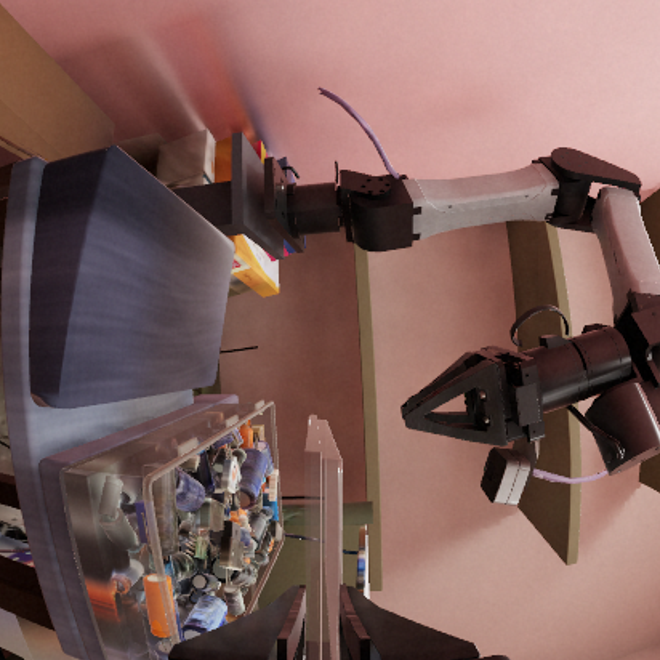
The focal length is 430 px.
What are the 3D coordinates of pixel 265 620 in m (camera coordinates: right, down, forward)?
(-0.016, 0.076, 0.094)

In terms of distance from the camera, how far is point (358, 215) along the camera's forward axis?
1.528 feet

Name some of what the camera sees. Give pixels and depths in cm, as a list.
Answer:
- greyish-beige carton (193, 164): 63.7 cm

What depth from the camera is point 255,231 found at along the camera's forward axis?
1.499ft

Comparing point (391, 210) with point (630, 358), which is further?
point (391, 210)

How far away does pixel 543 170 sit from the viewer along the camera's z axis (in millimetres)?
466

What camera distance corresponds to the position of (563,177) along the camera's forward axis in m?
0.45

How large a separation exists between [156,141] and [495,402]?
652 mm

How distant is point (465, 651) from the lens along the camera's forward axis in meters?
0.07

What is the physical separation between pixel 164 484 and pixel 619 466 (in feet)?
1.04

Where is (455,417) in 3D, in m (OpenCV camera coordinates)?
(0.109, 0.077, 0.359)

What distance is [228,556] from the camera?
0.18 metres

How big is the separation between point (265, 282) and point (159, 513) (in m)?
0.74

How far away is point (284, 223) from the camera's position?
461 millimetres

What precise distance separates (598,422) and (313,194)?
379 mm

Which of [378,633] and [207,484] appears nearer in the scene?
[378,633]

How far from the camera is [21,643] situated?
0.37 metres

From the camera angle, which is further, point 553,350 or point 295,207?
point 295,207
